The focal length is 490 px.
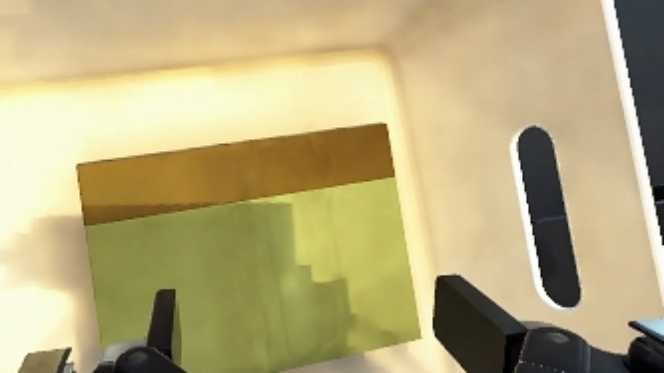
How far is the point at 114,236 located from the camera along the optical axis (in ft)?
0.855

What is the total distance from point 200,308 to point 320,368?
11.2 centimetres

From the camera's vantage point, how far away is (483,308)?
14.5cm

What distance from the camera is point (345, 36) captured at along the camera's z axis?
0.348 metres

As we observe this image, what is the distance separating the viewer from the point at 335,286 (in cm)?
32.0

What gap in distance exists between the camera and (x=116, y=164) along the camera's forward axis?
265 mm

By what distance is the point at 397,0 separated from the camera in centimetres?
31.3

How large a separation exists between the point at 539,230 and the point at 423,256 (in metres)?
0.082

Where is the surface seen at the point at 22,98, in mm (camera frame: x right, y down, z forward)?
(-201, -57, 275)

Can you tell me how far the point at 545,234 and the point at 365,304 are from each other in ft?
0.506

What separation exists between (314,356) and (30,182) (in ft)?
0.698

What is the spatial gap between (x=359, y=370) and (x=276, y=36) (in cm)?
23.9

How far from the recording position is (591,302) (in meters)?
0.286

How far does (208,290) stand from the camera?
11.13 inches

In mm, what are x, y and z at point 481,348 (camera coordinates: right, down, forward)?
(36, 44, 144)

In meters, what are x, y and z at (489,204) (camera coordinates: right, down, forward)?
(0.086, 0.012, 0.334)

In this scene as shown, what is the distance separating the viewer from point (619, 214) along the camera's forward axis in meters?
0.270

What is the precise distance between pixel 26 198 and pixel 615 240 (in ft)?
1.055
